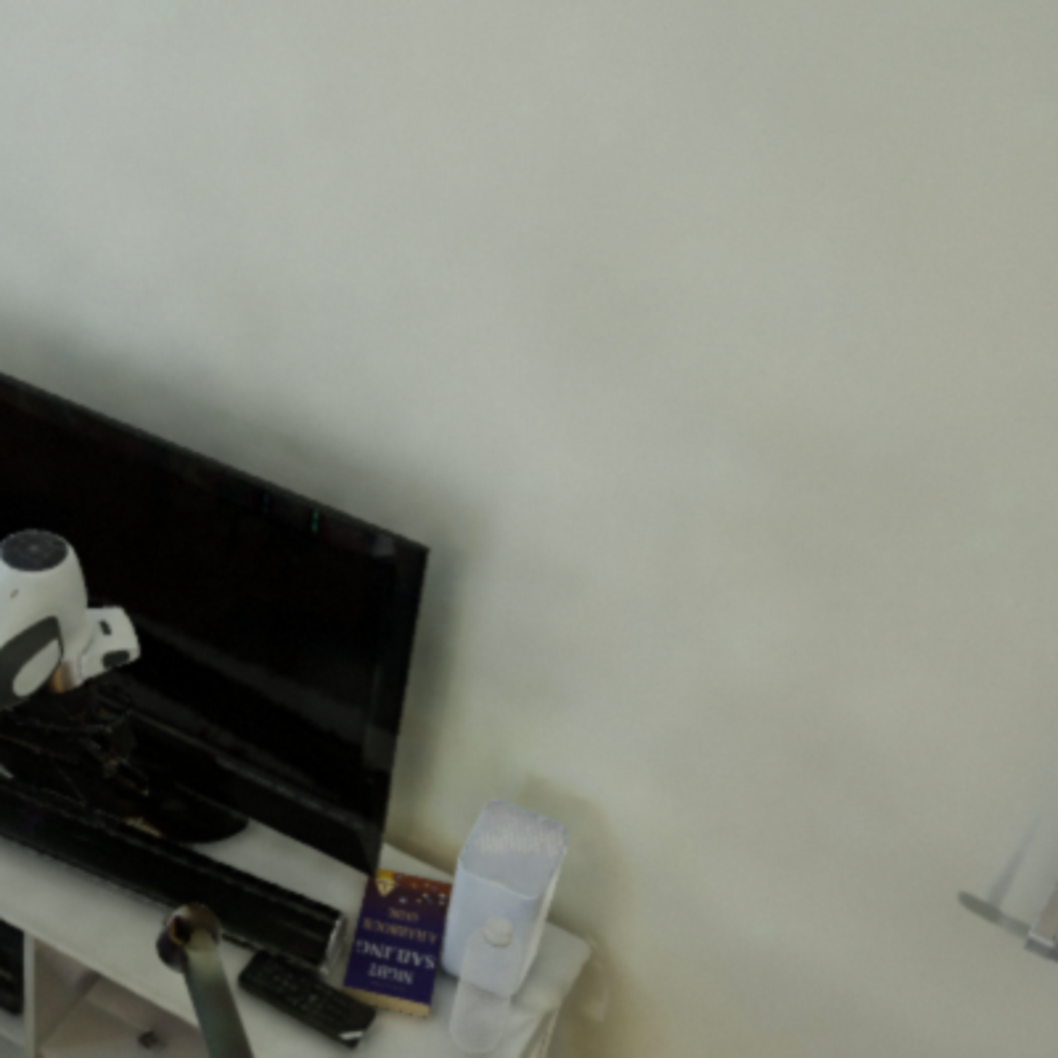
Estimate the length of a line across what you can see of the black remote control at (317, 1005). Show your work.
True size ≈ 16.2 cm
Endpoints: (246, 966), (367, 1032)
Size in pixels = √((367 - 246)² + (1032 - 966)²) = 138 px
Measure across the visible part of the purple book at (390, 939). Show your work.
True size ≈ 10.5 cm
Endpoints: (354, 932), (441, 951)
Size in pixels = √((441 - 354)² + (951 - 932)²) = 89 px
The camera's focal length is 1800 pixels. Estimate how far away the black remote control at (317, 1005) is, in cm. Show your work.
Depth = focal length · true size / size in pixels = 1800 · 16.2 / 138 = 211.3 cm
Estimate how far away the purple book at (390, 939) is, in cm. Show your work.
Depth = focal length · true size / size in pixels = 1800 · 10.5 / 89 = 212.4 cm
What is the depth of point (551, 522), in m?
1.927
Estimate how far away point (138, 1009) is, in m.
2.435
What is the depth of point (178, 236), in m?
2.009
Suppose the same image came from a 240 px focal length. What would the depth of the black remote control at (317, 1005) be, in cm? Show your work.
Depth = focal length · true size / size in pixels = 240 · 16.2 / 138 = 28.2 cm
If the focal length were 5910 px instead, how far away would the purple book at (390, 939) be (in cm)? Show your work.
Depth = focal length · true size / size in pixels = 5910 · 10.5 / 89 = 697.2 cm
